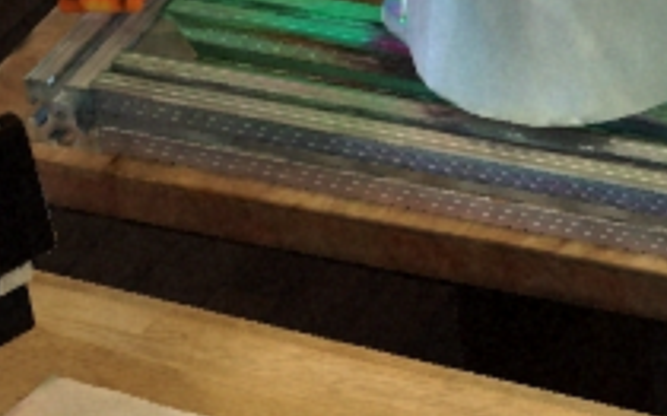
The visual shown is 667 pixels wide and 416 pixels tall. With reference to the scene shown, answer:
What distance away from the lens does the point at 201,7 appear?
288.3 cm

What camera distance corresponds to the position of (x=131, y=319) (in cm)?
264.3

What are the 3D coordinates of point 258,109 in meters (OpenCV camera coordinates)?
(-0.036, -0.047, 2.799)

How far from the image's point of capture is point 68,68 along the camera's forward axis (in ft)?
9.38

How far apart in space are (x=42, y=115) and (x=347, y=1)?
159mm

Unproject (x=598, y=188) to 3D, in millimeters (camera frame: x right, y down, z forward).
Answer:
(123, -9, 2720)

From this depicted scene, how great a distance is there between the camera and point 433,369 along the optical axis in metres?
2.59

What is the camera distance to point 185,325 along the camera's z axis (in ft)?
8.64

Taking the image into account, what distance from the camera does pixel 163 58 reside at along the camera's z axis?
284.7cm

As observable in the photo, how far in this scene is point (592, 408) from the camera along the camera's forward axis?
8.375 ft

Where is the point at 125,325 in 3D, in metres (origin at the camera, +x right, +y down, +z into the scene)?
(-0.094, 0.053, 2.640)

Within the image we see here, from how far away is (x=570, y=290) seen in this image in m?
2.75

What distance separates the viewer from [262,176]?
9.228ft
